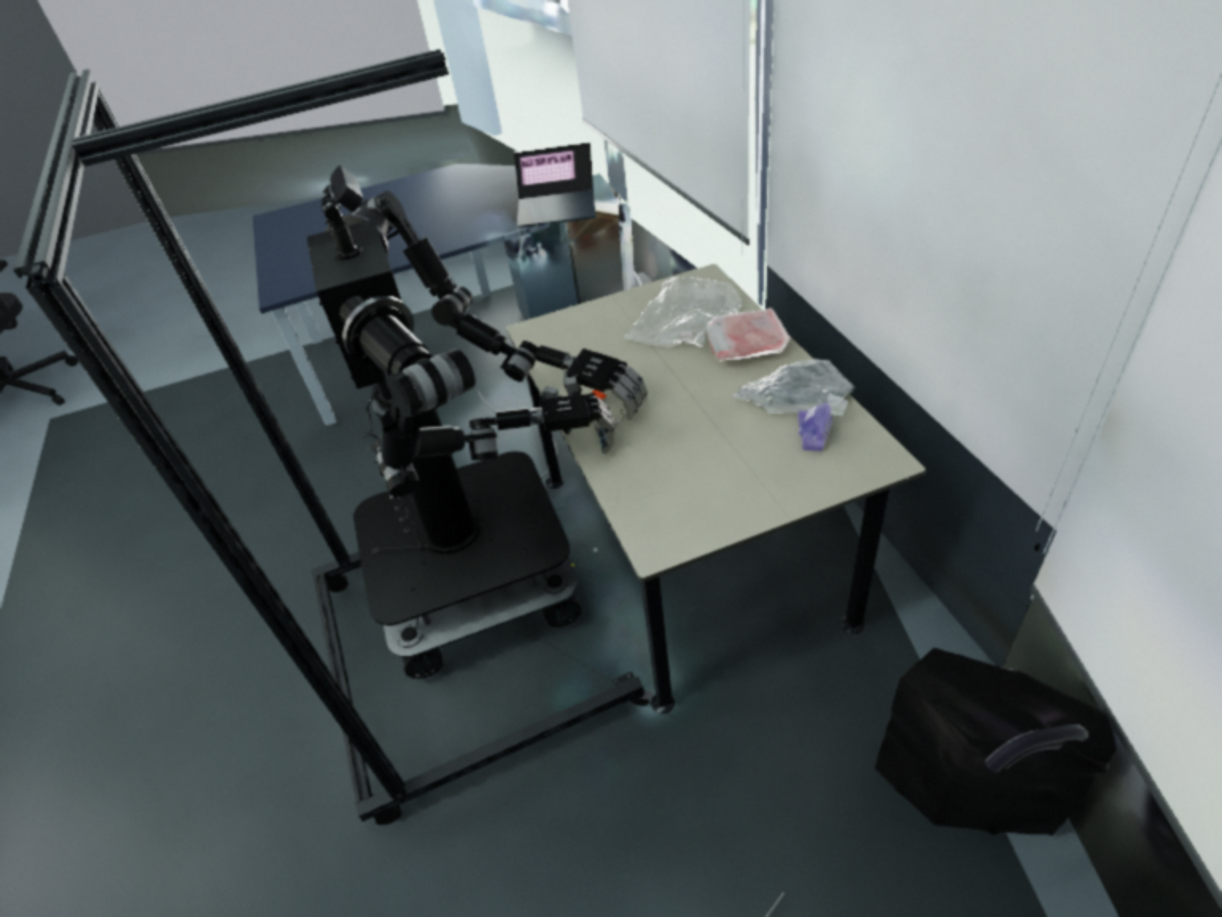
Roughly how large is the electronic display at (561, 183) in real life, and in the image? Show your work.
Physical size ≈ 34.2 cm
Endpoints: (517, 189), (593, 180)
Size in pixels = √((593 - 517)² + (189 - 180)²) = 77 px
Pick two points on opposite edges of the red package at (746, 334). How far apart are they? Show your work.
Physical size ≈ 23.0 cm
Endpoints: (709, 340), (784, 328)
Size in pixels = √((784 - 709)² + (340 - 328)²) = 76 px
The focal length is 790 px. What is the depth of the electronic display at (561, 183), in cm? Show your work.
Distance from the camera = focal length × physical size / size in pixels = 790 × 34.2 / 77 = 350.9 cm
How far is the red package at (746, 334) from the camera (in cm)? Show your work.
Distance from the camera = focal length × physical size / size in pixels = 790 × 23.0 / 76 = 239.1 cm
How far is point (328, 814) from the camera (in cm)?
233.2
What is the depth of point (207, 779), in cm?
245.4
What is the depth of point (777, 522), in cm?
195.0
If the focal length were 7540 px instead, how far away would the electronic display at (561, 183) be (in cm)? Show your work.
Distance from the camera = focal length × physical size / size in pixels = 7540 × 34.2 / 77 = 3348.9 cm
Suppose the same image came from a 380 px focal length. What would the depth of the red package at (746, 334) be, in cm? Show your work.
Distance from the camera = focal length × physical size / size in pixels = 380 × 23.0 / 76 = 115.0 cm
